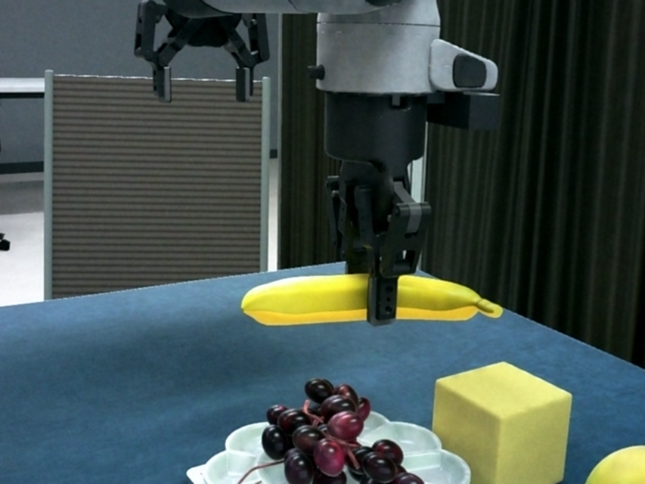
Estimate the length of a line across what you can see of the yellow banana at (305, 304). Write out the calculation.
Real size ≈ 3.5 cm
Opposite edges: (304, 276), (307, 323)
Size in pixels = √((307 - 304)² + (323 - 276)²) = 47 px
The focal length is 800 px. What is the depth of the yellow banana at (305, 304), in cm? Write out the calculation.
Distance = focal length · real size / size in pixels = 800 · 3.5 / 47 = 59.6 cm
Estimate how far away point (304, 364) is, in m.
0.78
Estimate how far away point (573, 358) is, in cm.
81.7
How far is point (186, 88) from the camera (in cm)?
175.0
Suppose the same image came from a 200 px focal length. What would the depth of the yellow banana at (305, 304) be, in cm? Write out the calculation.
Distance = focal length · real size / size in pixels = 200 · 3.5 / 47 = 14.9 cm
